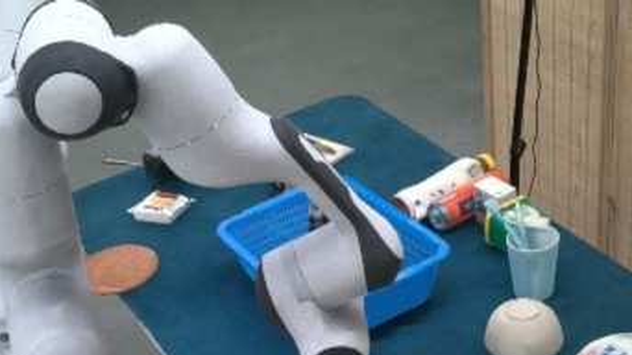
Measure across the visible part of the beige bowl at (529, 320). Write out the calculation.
Real size ≈ 11.0 cm
Edge pixels: (486, 330), (561, 330)
Size in pixels = 561 − 486 = 75 px
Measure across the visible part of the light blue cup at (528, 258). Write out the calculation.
Real size ≈ 6.8 cm
Edge pixels: (510, 258), (555, 258)
Size in pixels = 555 − 510 = 45 px
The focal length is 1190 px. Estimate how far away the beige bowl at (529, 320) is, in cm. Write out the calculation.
Depth = focal length × real size ÷ size in pixels = 1190 × 11.0 ÷ 75 = 174.5 cm
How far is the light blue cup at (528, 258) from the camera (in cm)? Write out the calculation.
Depth = focal length × real size ÷ size in pixels = 1190 × 6.8 ÷ 45 = 179.8 cm
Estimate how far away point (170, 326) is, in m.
2.014
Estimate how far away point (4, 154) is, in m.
1.276
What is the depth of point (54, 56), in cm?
118.3
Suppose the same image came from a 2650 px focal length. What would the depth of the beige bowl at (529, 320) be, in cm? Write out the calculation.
Depth = focal length × real size ÷ size in pixels = 2650 × 11.0 ÷ 75 = 388.7 cm
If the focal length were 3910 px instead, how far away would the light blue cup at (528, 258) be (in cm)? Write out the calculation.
Depth = focal length × real size ÷ size in pixels = 3910 × 6.8 ÷ 45 = 590.8 cm
